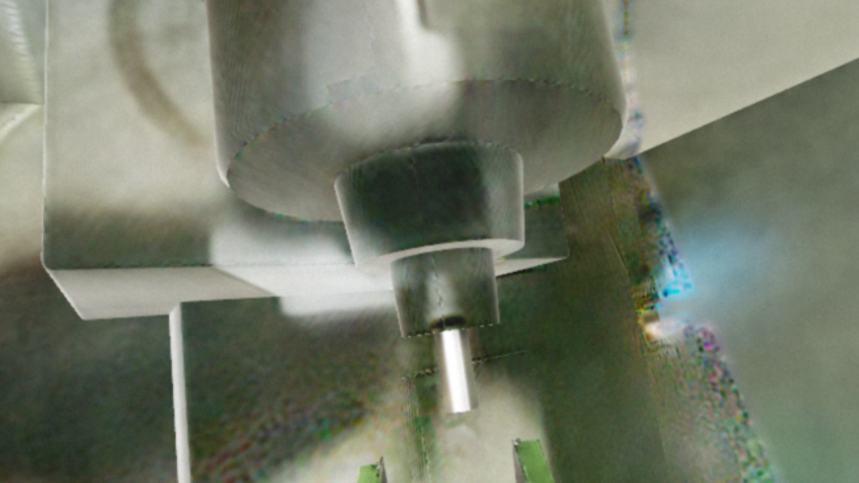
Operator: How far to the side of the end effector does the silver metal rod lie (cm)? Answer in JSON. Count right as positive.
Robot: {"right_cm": 0.7}
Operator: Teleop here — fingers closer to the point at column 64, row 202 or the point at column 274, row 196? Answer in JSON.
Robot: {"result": "point at column 274, row 196"}
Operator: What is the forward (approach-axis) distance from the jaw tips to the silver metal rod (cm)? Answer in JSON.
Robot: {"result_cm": 4.8}
